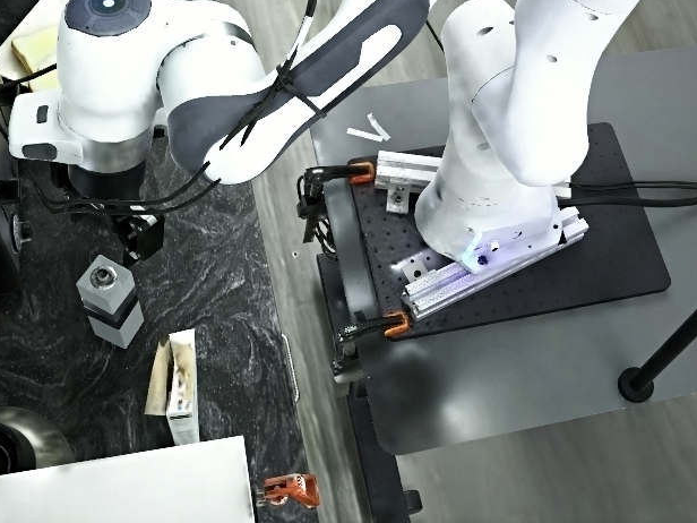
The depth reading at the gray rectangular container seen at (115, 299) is 1142 mm.
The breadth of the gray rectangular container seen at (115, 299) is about 63 mm.
